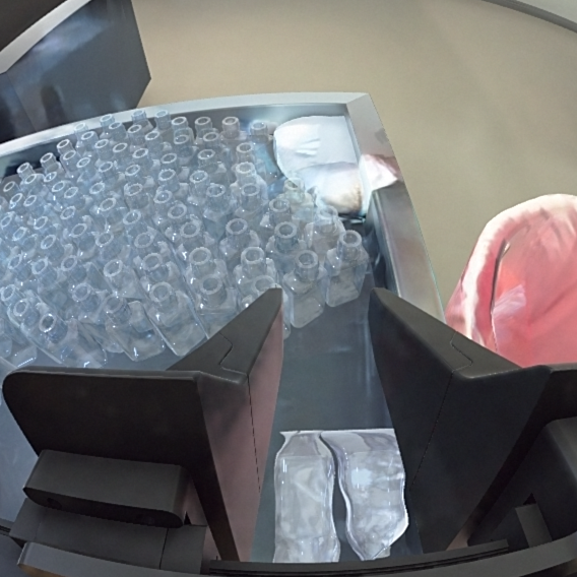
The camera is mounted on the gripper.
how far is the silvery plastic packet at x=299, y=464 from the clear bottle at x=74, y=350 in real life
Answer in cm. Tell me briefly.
Estimated: 20 cm.
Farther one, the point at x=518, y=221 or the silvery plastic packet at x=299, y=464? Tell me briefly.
The point at x=518, y=221.
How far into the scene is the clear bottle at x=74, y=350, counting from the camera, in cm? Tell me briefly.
Close to 28 cm.
